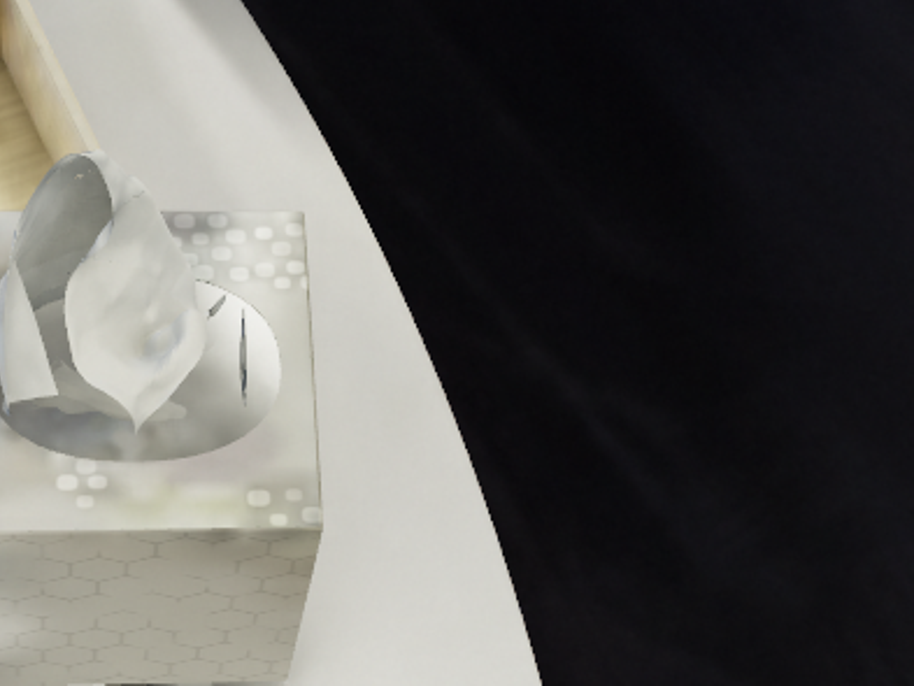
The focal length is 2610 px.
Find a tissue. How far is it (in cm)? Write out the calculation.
Position in the image: (63, 243)
Edges: (9, 263), (204, 348)
Size in the image = √((204 − 9)² + (348 − 263)²) = 213 px
Physical size ≈ 6.5 cm
Depth = focal length × physical size / size in the image = 2610 × 6.5 / 213 = 79.6 cm
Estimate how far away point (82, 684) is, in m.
0.892
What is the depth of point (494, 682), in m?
0.907
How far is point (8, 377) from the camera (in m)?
0.776
